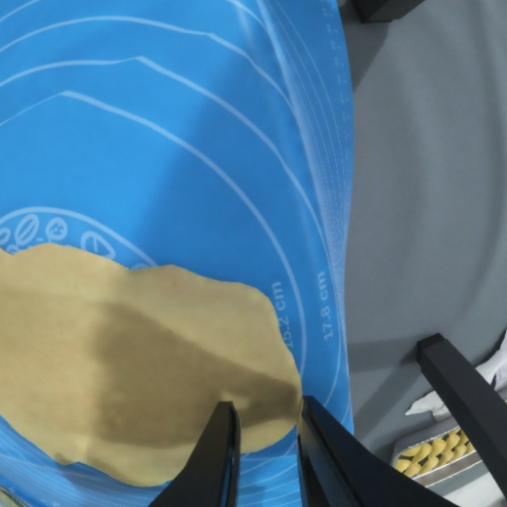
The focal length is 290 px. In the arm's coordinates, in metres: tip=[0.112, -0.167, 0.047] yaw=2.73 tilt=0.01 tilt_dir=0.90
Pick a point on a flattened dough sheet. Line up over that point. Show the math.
Flattened dough sheet: pixel (138, 372)
Spot straight below the gripper: (266, 404)
Offset right in the picture ≈ -0.041 m
Offset up in the picture ≈ 0.013 m
Picture right, in the arm's axes = (cos(yaw), sin(yaw)) = (cos(2.73), sin(2.73)) = (-0.916, 0.400)
Picture up, in the arm's axes = (-sin(yaw), cos(yaw)) = (-0.400, -0.916)
Move = offset right × picture right + offset up × picture up = -0.041 × (-0.916, 0.400) + 0.013 × (-0.400, -0.916) = (0.032, -0.028) m
Goal = tip + move = (0.112, -0.167) + (0.032, -0.028) = (0.144, -0.195) m
Length of the move = √(0.032² + (-0.028)²) = 0.043 m
Lined up to begin with (within 0.02 m)? 0.043 ≥ 0.02, so no
